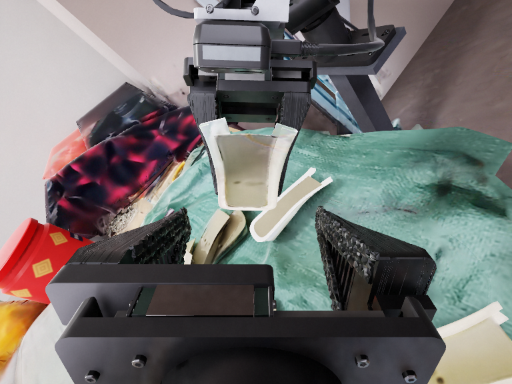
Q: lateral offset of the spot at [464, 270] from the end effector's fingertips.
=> right: 16.8 centimetres
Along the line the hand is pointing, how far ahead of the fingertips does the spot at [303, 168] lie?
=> 22.9 centimetres
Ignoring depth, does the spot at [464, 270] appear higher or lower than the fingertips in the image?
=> lower
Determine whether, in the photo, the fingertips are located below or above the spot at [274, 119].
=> below
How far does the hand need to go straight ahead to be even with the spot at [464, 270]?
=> 2.2 centimetres
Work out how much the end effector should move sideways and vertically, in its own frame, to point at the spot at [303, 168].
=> right: 7.1 centimetres, down: 6.9 centimetres
